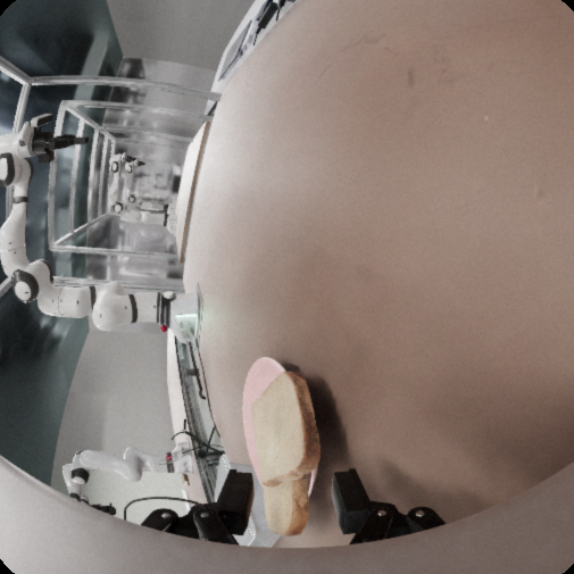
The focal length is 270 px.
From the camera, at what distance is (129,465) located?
1.021 meters

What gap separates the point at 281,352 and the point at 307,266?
123mm

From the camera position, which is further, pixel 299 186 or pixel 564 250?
pixel 299 186

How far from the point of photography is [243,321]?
49.6 cm

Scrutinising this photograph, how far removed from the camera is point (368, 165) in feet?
0.736

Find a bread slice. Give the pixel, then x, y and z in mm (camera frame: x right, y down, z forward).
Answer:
(287, 418), at (0, 123, 234)

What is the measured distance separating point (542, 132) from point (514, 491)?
0.672 ft

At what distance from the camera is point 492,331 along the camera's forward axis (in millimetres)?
123

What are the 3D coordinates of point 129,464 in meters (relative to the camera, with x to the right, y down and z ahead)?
(-0.811, 0.907, 1.028)

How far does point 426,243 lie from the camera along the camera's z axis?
0.170 meters

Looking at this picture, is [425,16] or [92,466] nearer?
[425,16]

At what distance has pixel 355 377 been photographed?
225 mm

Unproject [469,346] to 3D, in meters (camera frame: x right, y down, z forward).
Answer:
(0.109, 0.035, 0.136)

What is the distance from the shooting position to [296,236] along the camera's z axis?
1.112 feet

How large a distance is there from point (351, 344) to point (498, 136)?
201mm

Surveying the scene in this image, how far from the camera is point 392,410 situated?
18.3cm

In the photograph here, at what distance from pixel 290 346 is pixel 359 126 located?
0.862 feet

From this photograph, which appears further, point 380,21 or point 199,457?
point 199,457
